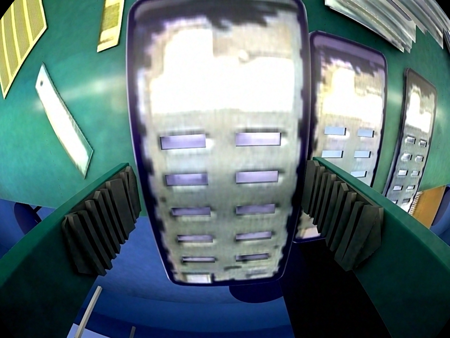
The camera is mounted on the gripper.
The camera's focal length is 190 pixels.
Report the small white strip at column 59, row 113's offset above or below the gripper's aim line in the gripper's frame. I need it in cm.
4.0 centimetres up
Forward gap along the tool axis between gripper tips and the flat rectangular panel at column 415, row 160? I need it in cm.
roughly 3.9 centimetres
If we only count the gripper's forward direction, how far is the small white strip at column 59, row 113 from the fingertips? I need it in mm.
roughly 39 millimetres
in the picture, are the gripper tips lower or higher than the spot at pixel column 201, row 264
higher
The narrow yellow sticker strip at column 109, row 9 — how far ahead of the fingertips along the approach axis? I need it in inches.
roughly 1.5 inches
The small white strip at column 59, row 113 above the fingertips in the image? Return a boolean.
true
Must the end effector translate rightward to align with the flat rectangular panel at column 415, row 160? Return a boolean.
true
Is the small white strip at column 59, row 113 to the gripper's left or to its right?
left
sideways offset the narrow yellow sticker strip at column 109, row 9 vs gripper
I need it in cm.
7.6 centimetres left
